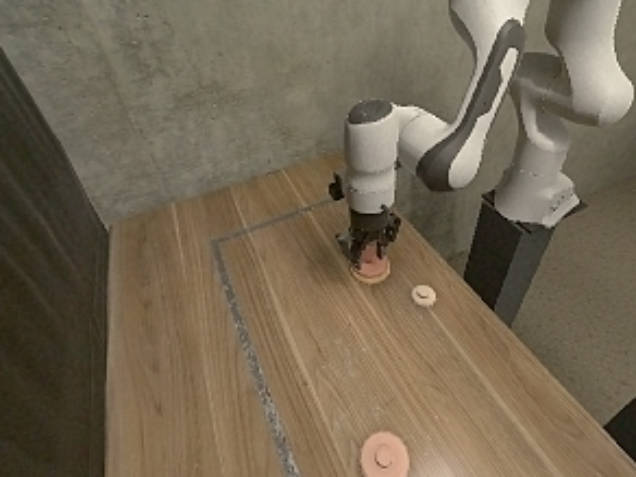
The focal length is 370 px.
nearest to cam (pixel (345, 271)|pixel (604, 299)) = pixel (345, 271)
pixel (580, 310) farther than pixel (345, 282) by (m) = 0.83
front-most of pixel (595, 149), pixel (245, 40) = pixel (245, 40)
